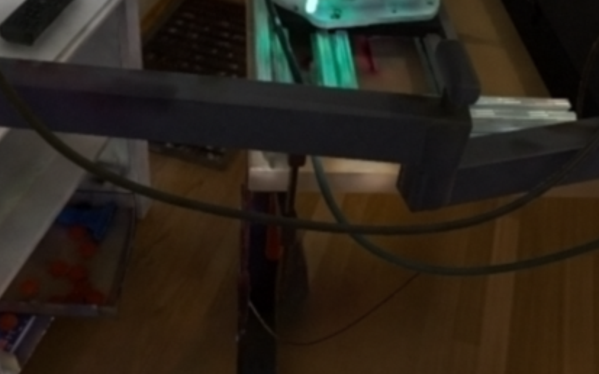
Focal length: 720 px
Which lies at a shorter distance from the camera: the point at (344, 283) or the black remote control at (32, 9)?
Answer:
black remote control at (32, 9)
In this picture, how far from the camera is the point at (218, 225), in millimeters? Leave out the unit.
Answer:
1668
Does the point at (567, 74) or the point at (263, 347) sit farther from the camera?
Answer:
point at (263, 347)
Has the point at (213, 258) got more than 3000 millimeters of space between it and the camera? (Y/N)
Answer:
N.
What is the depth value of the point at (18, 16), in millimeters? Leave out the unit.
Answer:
1050
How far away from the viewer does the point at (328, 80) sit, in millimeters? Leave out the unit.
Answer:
801
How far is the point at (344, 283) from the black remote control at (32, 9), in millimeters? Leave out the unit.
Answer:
861
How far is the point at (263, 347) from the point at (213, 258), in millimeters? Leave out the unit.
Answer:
346
